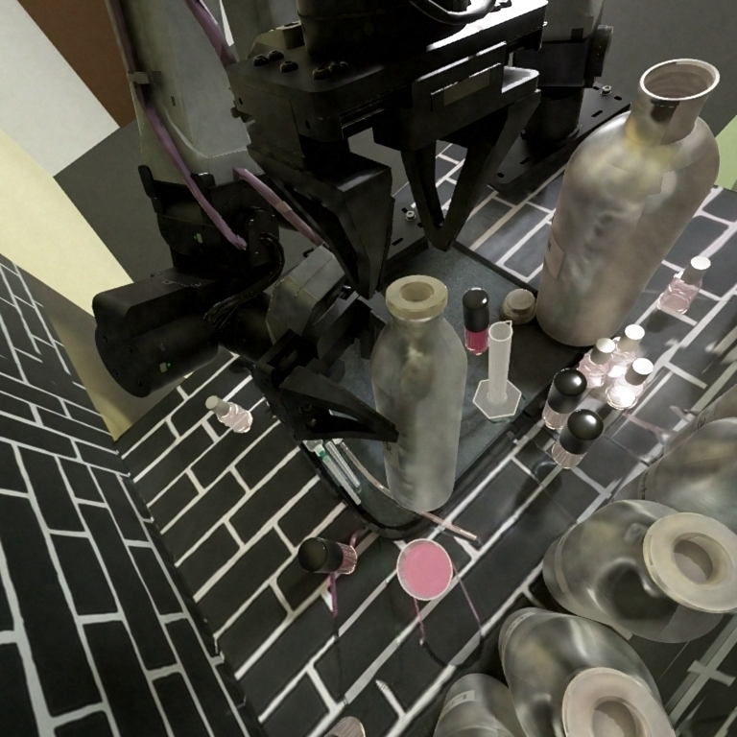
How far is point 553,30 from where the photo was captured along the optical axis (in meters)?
0.38

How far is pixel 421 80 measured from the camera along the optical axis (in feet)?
0.41

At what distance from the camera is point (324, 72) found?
0.12 m

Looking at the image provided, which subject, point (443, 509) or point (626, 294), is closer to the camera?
point (626, 294)

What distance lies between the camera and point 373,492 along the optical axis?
1.346 feet

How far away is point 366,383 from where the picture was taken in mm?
468

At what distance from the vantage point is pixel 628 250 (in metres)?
0.29

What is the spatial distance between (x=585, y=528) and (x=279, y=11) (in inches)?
14.70

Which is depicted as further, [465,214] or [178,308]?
[178,308]

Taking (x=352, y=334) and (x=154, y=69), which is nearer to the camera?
(x=154, y=69)

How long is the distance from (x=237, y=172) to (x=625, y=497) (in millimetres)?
370

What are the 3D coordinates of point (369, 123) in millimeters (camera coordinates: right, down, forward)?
(1, -86, 143)

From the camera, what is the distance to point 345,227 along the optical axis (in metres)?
0.15

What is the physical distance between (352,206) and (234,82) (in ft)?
0.21

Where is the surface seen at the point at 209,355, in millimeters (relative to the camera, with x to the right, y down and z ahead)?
(-120, -10, 311)

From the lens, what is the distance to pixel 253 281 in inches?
12.17
